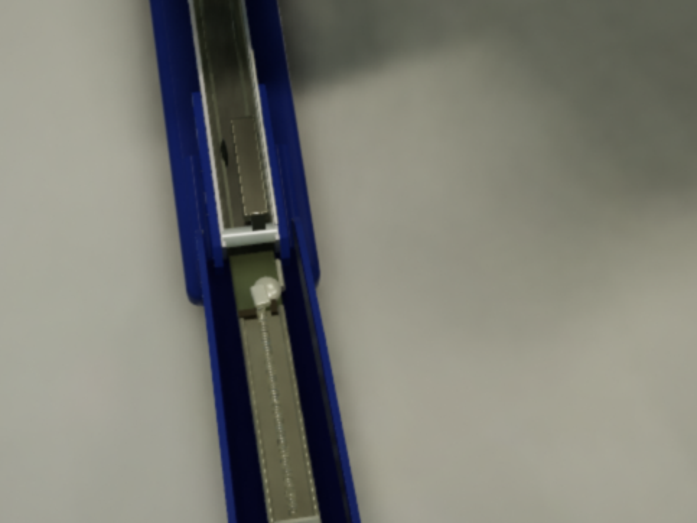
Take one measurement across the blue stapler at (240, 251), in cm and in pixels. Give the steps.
Real size: about 3.6 cm
Opposite edges: (181, 261), (315, 239)
Apparent size = sqrt((315 - 181)^2 + (261 - 239)^2) = 136 px
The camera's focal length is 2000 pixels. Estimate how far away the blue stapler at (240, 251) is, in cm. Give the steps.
Depth = focal length * real size / apparent size = 2000 * 3.6 / 136 = 52.9 cm
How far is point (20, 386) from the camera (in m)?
0.525
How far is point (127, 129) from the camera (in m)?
0.555
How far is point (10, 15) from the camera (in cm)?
57.0
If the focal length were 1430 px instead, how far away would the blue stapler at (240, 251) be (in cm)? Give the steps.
Depth = focal length * real size / apparent size = 1430 * 3.6 / 136 = 37.9 cm
